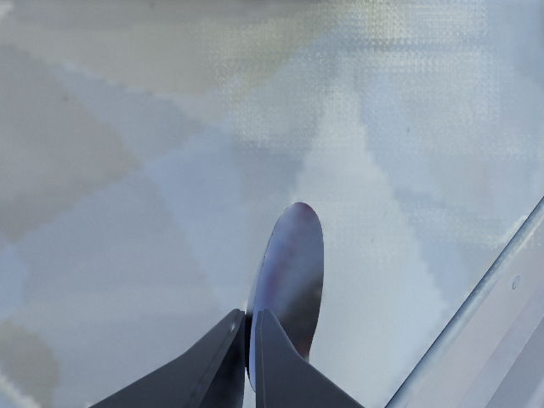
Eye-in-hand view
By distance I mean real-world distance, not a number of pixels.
1. Report the point-to-point distance between the spot at (229, 388) and the spot at (259, 70).
131 mm
2. Report the point-to-point distance between the spot at (94, 232) and the spot at (291, 291).
66 mm
3. Report the point-to-point distance between the spot at (467, 393) and the spot at (444, 82).
199 mm
4. For my depth test, please say which of the spot at (444, 82) and the spot at (94, 232) is the farther object.
The spot at (444, 82)
